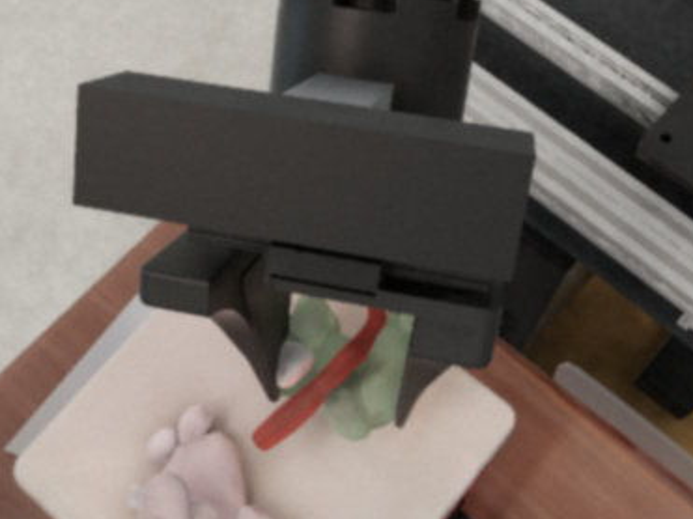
Please report the distance between the lens and the point at (432, 299).
(1) 110 centimeters
(2) 51 centimeters
(3) 24 centimeters
-> 3
Relative to the camera, is the point at (84, 167) farther off than the pink pig plush seen at (185, 516)?
(1) No
(2) Yes
-> 1
Range to the point at (314, 406)?
(1) 80 centimeters
(2) 34 centimeters
(3) 124 centimeters
(4) 52 centimeters
-> 2
depth from camera for the point at (284, 131)
(1) 18 centimeters
(2) 36 centimeters
-> 1
what is distance between the point at (439, 86) and the pink pig plush seen at (185, 516)
(1) 18 centimeters
(2) 9 centimeters
(3) 37 centimeters
(4) 4 centimeters
-> 1
how far between the point at (284, 131) and the point at (449, 17)
(1) 8 centimeters
(2) 4 centimeters
(3) 6 centimeters
(4) 3 centimeters
-> 1
Please give distance of the point at (84, 167) from the point at (314, 406).
(1) 8 centimeters
(2) 4 centimeters
(3) 17 centimeters
-> 3
